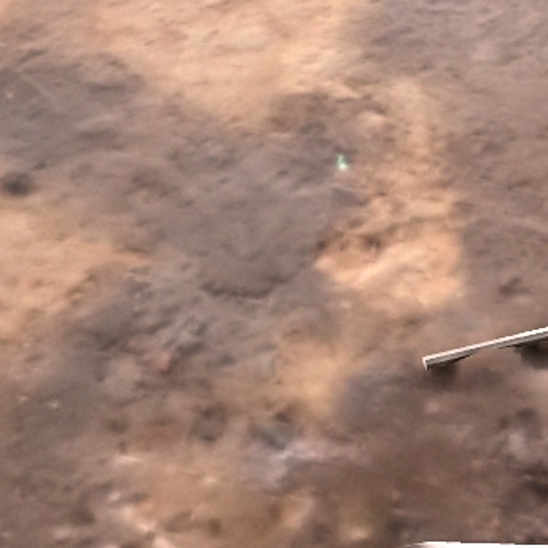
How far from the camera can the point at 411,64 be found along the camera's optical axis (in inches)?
20.90

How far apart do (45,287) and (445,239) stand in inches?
7.31

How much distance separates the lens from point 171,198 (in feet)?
1.599

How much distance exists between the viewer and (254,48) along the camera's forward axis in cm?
54.7

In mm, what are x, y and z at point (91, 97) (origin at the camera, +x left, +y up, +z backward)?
(97, 93, -531)

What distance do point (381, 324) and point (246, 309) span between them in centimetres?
6.1

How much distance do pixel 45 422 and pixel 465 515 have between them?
175 mm

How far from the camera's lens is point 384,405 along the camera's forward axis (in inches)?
16.18

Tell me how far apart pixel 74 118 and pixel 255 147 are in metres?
0.099

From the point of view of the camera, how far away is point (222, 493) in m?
0.392

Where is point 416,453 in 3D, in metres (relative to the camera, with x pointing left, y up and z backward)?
(-0.057, -0.071, -0.397)

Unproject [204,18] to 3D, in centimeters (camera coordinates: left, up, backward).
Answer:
(3.9, 14.4, -56.5)

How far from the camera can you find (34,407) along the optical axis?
1.381 ft

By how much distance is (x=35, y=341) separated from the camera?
441 millimetres

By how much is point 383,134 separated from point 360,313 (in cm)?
10.8

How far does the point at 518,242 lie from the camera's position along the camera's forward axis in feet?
1.504

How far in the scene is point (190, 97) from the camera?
1.727 ft
